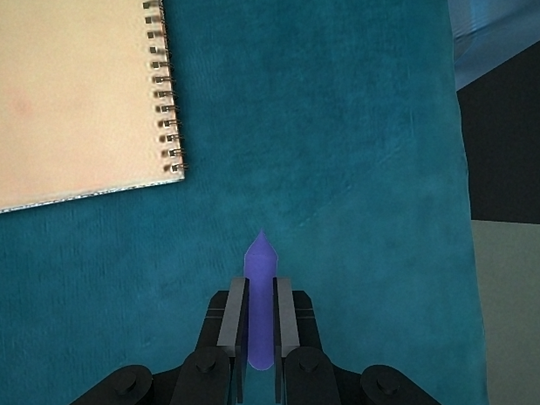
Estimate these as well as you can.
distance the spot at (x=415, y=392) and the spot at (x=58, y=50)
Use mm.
224

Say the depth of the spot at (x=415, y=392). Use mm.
71

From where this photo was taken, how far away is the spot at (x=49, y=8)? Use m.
0.172

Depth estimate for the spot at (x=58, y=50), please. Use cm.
17.3

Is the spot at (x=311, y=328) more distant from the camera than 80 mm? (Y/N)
Y.

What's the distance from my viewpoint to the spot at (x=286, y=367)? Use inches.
3.1

